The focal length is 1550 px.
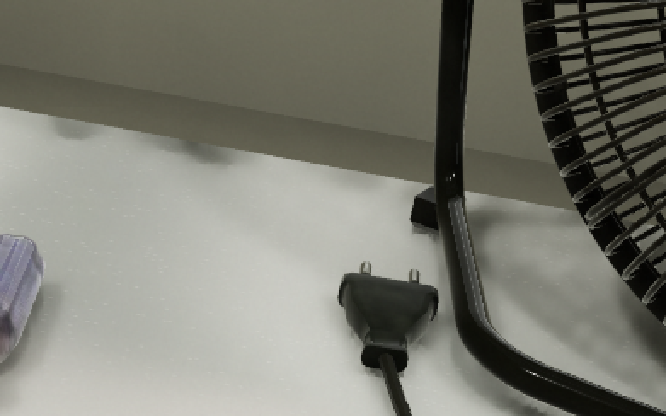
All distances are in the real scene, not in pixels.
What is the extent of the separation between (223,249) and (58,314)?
3.18 inches

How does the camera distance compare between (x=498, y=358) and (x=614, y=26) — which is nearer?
(x=498, y=358)

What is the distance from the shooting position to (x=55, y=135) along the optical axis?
2.066 ft

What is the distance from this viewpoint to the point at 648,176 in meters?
0.47

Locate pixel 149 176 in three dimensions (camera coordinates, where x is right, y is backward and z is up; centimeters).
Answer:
(-7.2, -60.7, 1.2)

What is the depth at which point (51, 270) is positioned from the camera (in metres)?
0.53

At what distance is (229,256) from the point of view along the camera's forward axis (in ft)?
1.82

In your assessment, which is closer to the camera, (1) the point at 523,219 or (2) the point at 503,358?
(2) the point at 503,358

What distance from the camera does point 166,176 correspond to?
24.01 inches

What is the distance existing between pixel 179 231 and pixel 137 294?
0.176ft

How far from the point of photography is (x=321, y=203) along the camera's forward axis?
0.61m

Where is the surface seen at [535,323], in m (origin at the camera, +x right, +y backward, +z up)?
(0.071, -0.545, -0.040)

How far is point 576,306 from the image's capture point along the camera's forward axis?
0.56 m

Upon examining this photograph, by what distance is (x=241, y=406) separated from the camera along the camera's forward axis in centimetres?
46.6

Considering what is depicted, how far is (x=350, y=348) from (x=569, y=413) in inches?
3.00

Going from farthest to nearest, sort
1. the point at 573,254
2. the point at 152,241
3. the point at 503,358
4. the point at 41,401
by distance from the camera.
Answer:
the point at 573,254 → the point at 152,241 → the point at 503,358 → the point at 41,401

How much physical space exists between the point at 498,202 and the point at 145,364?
20.8 centimetres
